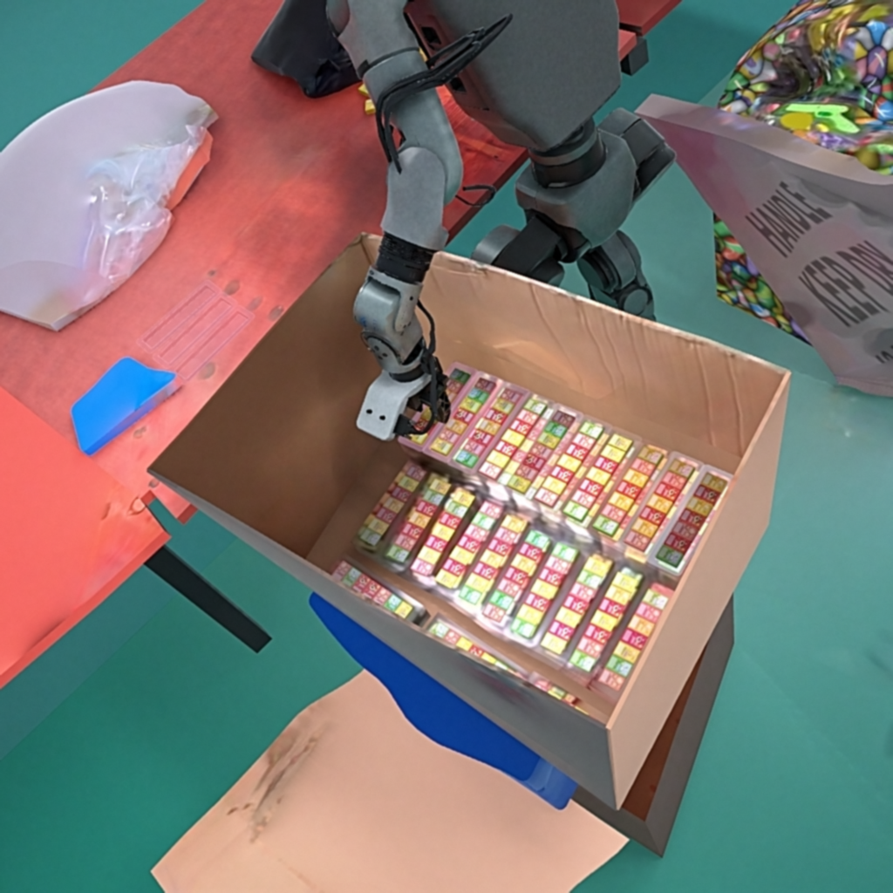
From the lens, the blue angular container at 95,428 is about 1.2 metres away.
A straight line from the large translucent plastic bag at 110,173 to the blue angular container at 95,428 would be 0.4 metres long.
